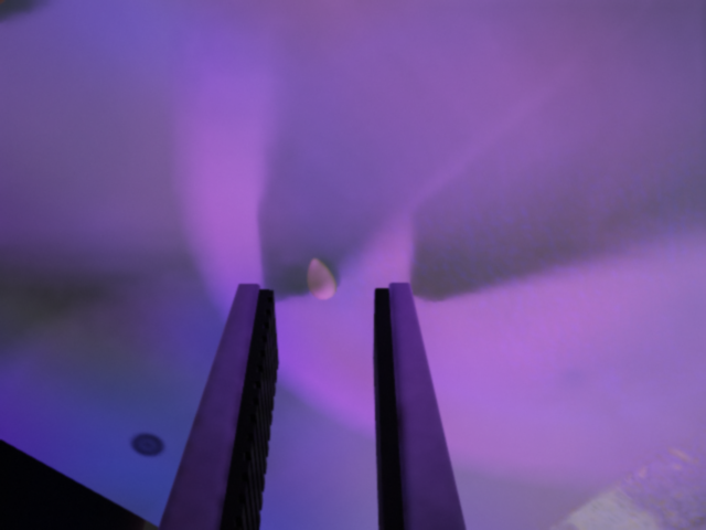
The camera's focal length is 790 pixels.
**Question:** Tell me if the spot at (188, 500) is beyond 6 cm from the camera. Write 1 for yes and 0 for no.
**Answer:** 1

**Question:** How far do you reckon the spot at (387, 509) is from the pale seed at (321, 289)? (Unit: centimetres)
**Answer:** 7.3 cm

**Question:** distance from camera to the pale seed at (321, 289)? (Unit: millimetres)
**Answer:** 184 mm

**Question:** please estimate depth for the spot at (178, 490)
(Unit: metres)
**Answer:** 0.121 m

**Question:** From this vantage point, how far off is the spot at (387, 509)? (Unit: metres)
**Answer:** 0.119 m

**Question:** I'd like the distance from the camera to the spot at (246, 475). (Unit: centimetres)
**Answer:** 12.5 cm

